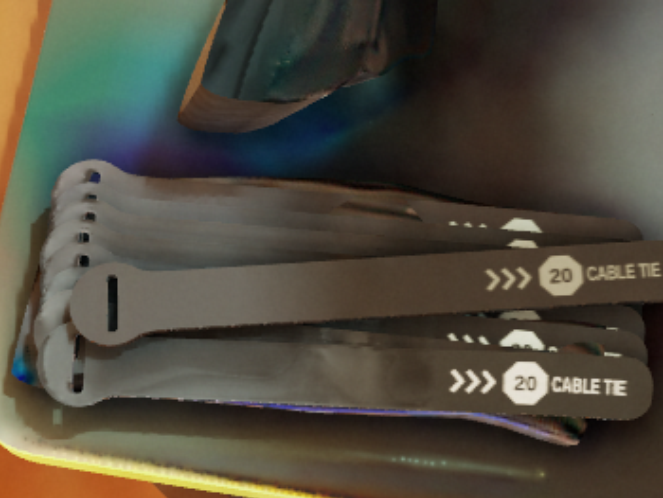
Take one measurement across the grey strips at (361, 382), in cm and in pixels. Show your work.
Actual size ~ 20.3 cm
Endpoints: (36, 362), (651, 400)
Size in the image = sqrt((651 - 36)**2 + (400 - 362)**2) = 616 px
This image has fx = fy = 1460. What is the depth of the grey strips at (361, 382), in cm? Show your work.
Depth = focal length * actual size / size in the image = 1460 * 20.3 / 616 = 48.1 cm
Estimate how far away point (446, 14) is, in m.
0.532
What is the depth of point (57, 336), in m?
0.495
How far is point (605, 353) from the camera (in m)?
0.473
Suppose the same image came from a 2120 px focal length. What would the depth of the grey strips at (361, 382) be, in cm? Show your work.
Depth = focal length * actual size / size in the image = 2120 * 20.3 / 616 = 69.9 cm
